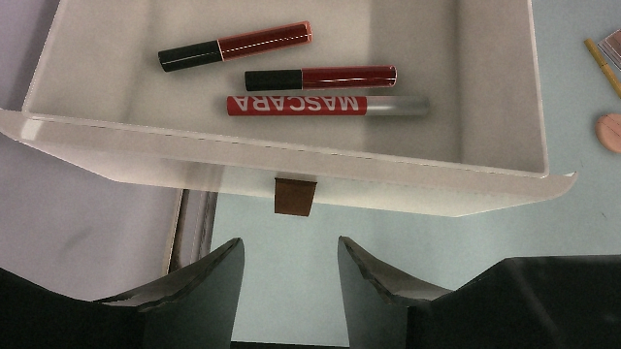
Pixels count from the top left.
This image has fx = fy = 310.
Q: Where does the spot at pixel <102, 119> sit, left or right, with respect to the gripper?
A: It's left for the spot at pixel <102, 119>.
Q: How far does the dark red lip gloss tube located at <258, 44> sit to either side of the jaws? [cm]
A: That's 2.2 cm left.
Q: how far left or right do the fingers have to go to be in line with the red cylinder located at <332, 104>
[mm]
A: Estimate: 27 mm right.
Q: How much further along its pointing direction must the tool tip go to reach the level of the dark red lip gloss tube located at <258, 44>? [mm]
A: The dark red lip gloss tube located at <258, 44>: 130 mm.
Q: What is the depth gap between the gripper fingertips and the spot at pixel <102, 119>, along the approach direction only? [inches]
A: I'd say 2.9 in.
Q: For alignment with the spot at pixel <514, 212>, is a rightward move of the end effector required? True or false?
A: True.
